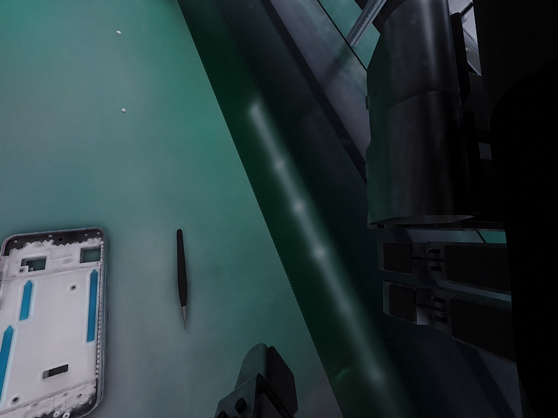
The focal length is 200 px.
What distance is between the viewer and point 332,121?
21.38 inches

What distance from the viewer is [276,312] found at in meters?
0.277

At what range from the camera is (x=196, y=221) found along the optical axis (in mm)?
285

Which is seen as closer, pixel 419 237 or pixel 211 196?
pixel 211 196

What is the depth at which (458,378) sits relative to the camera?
35.8 cm

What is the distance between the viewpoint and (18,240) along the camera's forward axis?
0.197m

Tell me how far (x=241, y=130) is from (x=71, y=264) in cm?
31.9

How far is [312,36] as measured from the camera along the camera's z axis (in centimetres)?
71.8

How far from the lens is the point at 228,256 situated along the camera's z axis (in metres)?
0.282

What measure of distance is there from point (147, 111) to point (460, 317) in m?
0.440

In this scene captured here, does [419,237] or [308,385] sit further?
[419,237]

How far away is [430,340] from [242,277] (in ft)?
1.226

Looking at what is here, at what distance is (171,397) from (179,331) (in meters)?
0.059

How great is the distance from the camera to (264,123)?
430 mm

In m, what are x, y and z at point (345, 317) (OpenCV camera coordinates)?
(0.108, 0.174, 0.320)

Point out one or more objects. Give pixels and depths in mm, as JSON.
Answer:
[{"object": "black tweezers", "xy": [183, 283], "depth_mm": 241}]

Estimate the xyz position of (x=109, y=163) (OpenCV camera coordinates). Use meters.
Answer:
(-0.231, -0.063, 0.271)

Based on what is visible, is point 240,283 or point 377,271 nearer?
point 240,283
